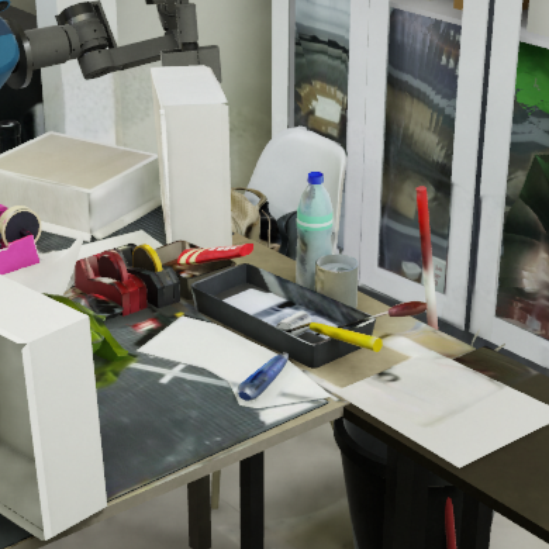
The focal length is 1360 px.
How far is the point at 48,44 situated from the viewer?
3.224 meters

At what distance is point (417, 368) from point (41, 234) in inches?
36.24

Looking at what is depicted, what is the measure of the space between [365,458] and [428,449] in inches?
29.85

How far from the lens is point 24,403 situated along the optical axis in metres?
2.012

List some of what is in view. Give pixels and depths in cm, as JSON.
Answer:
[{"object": "cutting mat", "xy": [131, 392], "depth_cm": 224.6}, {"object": "large white cardboard box", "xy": [189, 137], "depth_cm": 264.6}, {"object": "white paper", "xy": [430, 411], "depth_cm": 219.7}]

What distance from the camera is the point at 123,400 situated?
2.221 meters

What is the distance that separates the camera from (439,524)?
2.885 metres

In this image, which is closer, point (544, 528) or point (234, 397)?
point (544, 528)

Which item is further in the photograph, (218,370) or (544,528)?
(218,370)

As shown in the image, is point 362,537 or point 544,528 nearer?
point 544,528

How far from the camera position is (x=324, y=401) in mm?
2221

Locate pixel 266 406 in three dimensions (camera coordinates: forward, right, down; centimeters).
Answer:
(220.5, -1.3, 21.4)

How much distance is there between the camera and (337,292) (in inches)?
97.91

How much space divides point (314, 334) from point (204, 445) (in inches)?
15.41

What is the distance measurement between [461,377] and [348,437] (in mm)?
661

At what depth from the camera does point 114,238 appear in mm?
2802

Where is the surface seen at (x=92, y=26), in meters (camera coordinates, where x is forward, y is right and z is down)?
(3.297, -0.442, -0.603)

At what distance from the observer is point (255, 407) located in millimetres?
2201
